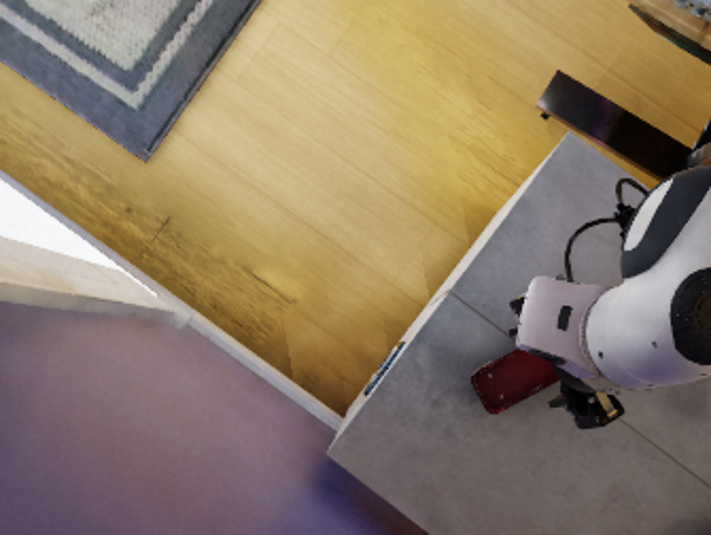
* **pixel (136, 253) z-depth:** 1.9 metres
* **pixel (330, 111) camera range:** 1.9 metres
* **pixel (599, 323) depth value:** 0.9 metres
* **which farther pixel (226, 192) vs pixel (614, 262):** pixel (226, 192)
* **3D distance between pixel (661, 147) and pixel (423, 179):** 0.4 metres
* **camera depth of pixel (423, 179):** 1.9 metres
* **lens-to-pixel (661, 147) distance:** 1.8 metres
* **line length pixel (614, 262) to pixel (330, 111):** 0.9 metres
